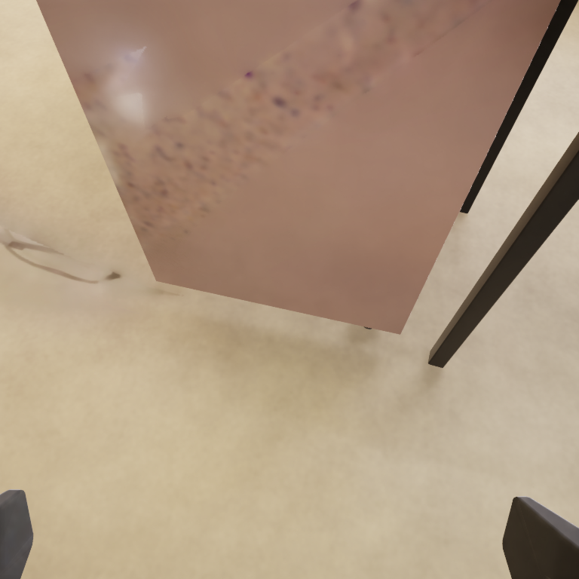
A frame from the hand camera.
The depth at pixel (217, 326) is 98.6 cm.
Of pixel (69, 211) and pixel (362, 566), nearest the camera position is pixel (362, 566).
From the lens, pixel (286, 565) is about 78.9 cm away.
Pixel (325, 96) is at a depth of 51.8 cm.
The direct distance between pixel (104, 513) and pixel (325, 96) works out to 73.3 cm.
The depth of pixel (104, 513) is 82.4 cm.
As far as I can tell, pixel (500, 485) is 84.7 cm from the camera.
The Euclidean distance from pixel (362, 566) to pixel (500, 485) measures 27.1 cm.
